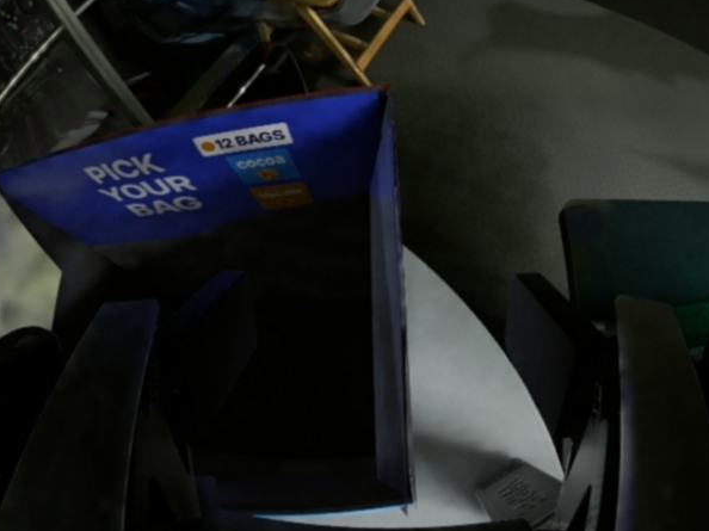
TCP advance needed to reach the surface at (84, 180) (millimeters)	56
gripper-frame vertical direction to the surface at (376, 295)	down
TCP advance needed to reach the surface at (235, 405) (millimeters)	159
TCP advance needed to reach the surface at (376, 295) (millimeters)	44
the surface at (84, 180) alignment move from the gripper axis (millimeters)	left 151, up 30
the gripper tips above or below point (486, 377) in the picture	above
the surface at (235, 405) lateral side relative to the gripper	left
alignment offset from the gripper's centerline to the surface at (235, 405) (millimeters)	left 134, down 180
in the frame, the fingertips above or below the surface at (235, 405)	above
